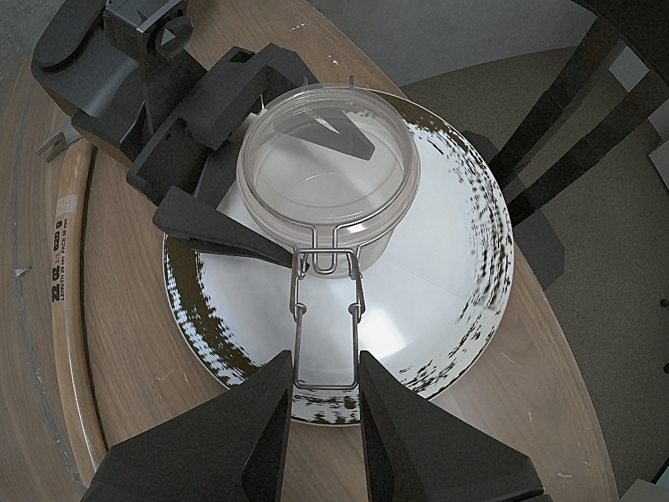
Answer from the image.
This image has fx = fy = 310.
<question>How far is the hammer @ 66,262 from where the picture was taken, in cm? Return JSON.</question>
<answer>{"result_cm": 20.1}</answer>
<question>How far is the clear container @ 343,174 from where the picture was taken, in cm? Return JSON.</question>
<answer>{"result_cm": 11.2}</answer>
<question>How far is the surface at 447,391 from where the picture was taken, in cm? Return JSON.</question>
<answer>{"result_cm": 19.5}</answer>
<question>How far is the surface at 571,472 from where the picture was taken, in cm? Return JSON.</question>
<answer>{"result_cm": 16.5}</answer>
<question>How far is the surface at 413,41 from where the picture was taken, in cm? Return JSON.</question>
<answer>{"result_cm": 106.8}</answer>
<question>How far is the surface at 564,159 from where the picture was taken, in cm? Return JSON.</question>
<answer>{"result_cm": 39.9}</answer>
